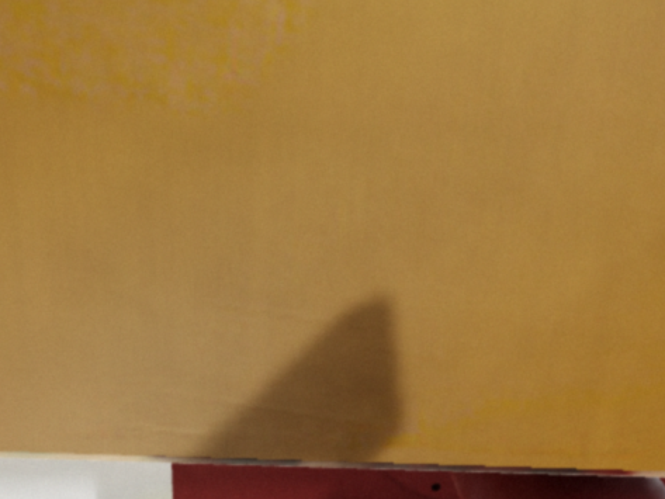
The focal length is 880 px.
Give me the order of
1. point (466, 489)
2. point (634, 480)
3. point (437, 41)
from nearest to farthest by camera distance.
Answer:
point (437, 41), point (634, 480), point (466, 489)

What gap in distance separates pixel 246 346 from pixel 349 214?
0.024m

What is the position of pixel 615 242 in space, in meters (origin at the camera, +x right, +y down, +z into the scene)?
(0.041, -0.001, 0.125)

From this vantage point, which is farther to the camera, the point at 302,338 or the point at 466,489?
the point at 466,489

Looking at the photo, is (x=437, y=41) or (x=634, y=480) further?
(x=634, y=480)

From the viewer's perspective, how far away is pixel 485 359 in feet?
0.423

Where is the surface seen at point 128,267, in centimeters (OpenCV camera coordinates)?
(-2.7, 0.3, 11.9)

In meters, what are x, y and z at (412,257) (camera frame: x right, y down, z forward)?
(0.011, 0.001, 0.122)

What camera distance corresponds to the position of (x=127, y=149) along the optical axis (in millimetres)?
114

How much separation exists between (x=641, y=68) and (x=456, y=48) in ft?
0.085

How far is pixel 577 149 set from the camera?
120 millimetres

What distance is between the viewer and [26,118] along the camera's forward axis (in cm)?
11.1

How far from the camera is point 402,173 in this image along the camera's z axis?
0.388 ft

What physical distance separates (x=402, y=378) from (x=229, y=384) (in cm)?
2.5

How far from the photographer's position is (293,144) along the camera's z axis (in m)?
0.116

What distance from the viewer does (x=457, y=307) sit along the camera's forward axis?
12.6 cm

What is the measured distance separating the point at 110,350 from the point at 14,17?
44 millimetres

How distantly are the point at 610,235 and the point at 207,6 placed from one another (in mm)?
63

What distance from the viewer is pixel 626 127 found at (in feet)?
0.391

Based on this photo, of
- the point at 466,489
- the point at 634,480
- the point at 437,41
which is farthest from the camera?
the point at 466,489

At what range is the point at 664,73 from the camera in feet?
0.385

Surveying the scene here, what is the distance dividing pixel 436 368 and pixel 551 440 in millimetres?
23
